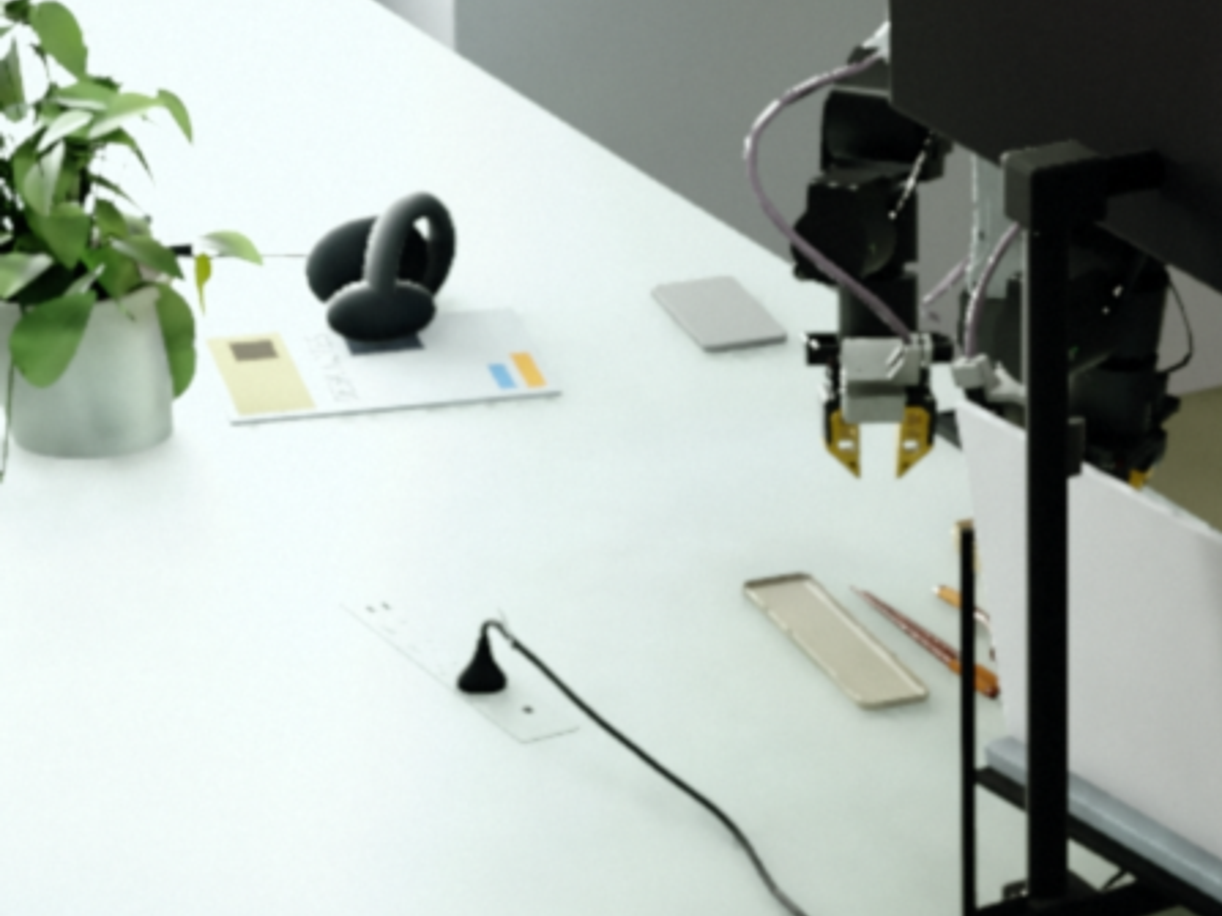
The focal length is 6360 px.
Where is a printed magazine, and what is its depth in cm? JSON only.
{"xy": [438, 359], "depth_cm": 498.9}
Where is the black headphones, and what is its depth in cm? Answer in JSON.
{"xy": [367, 285], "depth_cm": 501.6}
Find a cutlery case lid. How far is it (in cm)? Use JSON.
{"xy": [867, 674], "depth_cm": 442.1}
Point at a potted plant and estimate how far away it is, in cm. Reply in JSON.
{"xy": [113, 280], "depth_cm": 477.0}
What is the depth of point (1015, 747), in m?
4.020
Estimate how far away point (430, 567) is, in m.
4.614
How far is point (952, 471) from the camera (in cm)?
477.5
